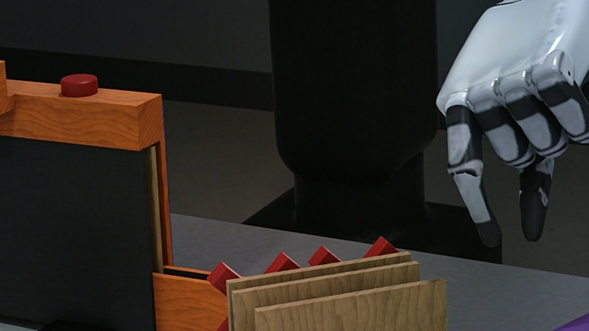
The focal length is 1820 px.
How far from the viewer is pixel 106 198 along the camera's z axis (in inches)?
46.97

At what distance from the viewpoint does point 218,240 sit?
1421 mm

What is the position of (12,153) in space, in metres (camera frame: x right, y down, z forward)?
(-0.188, -0.008, 1.219)

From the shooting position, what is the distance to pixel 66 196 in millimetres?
1208

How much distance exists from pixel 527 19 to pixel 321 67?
0.65 meters

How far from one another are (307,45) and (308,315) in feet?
2.25

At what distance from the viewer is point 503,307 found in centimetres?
126.0

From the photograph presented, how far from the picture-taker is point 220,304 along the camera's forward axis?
117.9 centimetres

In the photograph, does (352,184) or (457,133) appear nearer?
(457,133)

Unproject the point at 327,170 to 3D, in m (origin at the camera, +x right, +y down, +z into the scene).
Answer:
(0.030, 0.004, 1.662)

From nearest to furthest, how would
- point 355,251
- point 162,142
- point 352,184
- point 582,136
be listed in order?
point 582,136
point 162,142
point 355,251
point 352,184

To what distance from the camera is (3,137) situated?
1.22m

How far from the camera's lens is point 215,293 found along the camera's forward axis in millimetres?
1178

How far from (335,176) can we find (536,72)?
2.403 feet

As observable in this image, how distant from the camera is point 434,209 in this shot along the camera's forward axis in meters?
1.76

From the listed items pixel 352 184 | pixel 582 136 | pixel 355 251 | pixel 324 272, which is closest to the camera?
pixel 582 136

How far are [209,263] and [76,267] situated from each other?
171 millimetres

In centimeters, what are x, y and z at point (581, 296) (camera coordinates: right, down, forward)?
(20.1, 9.2, 127.4)

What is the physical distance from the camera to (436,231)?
170.7 cm

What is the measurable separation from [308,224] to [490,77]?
2.514 ft

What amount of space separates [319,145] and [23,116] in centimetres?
49.3

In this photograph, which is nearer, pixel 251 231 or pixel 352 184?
pixel 251 231

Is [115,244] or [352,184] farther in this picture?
[352,184]
